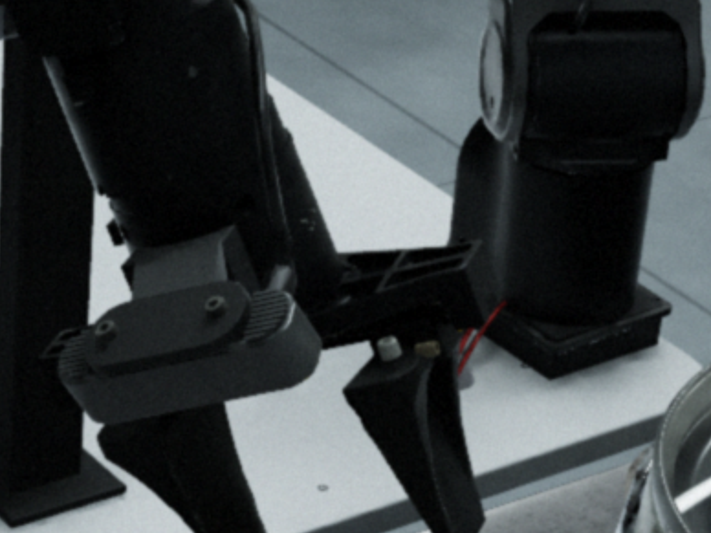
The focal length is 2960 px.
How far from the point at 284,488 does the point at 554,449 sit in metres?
0.13

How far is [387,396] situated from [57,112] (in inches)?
15.82

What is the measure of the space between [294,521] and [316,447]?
0.207 feet

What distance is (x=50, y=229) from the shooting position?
1.24 meters

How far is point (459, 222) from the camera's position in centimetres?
146.5

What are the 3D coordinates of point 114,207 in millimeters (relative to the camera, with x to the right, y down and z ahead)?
(-70, -17, 863)

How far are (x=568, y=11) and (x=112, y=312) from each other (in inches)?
24.46

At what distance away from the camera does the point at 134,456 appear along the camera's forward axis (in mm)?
888

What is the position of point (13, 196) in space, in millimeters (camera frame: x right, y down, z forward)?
(-141, -29, 1228)

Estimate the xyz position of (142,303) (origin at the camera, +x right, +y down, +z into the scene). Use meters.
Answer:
(-0.058, 0.010, 0.806)

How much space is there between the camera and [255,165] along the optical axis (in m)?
0.85

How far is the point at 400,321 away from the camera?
865 millimetres

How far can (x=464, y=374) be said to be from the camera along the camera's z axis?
4.703 ft

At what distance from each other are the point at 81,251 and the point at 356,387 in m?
0.42

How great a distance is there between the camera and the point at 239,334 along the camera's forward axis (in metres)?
0.78

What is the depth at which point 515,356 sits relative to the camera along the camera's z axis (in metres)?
1.45

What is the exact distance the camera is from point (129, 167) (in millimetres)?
841

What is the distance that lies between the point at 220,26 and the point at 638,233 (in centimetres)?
61.2
